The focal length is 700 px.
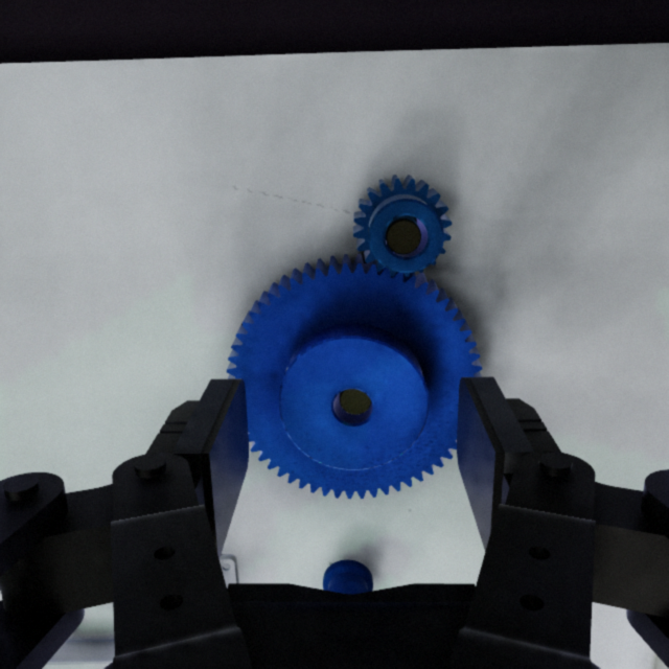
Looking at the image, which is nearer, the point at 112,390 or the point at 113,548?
the point at 113,548

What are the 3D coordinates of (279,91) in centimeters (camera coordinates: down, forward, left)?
(-5.5, 15.7, 1.2)

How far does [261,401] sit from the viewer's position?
171mm

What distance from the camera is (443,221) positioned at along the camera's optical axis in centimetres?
15.6

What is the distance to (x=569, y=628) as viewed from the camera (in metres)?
0.07

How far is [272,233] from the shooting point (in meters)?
0.17

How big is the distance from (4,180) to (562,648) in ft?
0.51

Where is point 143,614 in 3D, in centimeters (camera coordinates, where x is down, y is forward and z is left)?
(2.9, 7.3, 2.0)

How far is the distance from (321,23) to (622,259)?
90 mm

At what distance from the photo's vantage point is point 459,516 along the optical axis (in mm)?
192

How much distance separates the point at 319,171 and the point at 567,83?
0.06 metres

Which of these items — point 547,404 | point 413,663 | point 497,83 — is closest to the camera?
point 413,663

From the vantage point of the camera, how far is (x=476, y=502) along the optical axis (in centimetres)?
13.6

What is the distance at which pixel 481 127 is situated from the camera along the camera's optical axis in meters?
0.16

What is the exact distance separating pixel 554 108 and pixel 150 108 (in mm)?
92

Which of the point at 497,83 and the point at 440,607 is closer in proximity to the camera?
the point at 440,607

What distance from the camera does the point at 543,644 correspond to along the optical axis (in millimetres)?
68
